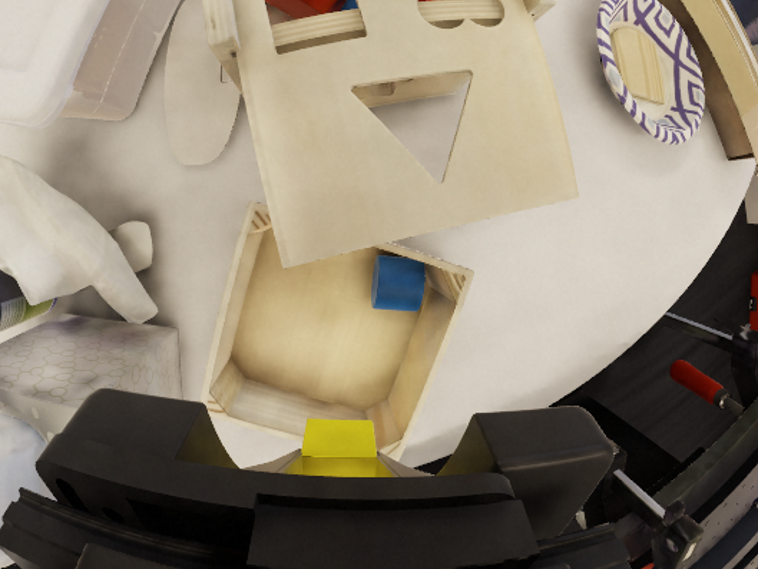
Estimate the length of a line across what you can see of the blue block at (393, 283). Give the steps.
Physical span ~ 3.3 cm
Edge pixels: (372, 281), (423, 286)
Span in the image = sqrt((423 - 372)**2 + (286 - 281)**2) = 51 px
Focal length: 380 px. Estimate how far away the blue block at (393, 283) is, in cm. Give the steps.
Depth = focal length * physical span / span in the image = 380 * 3.3 / 51 = 24.6 cm
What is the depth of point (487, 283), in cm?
28.1
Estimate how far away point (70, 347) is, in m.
0.194
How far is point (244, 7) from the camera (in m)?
0.118
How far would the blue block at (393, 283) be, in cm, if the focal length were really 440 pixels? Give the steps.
Depth = focal length * physical span / span in the image = 440 * 3.3 / 51 = 28.5 cm
